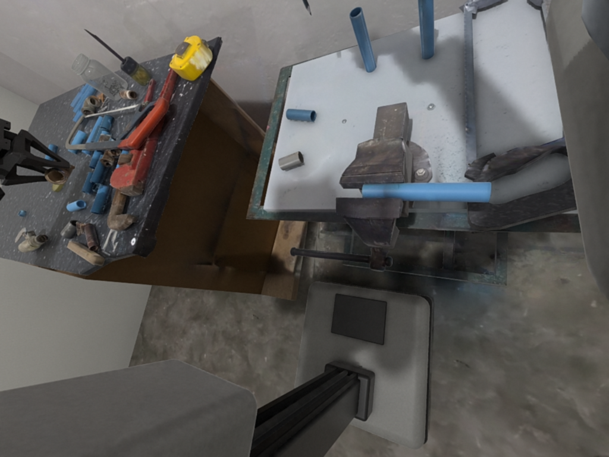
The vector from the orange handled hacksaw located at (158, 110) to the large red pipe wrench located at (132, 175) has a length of 143mm.
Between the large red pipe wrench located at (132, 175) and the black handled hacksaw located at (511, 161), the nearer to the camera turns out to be the black handled hacksaw.
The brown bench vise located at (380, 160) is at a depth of 335mm.
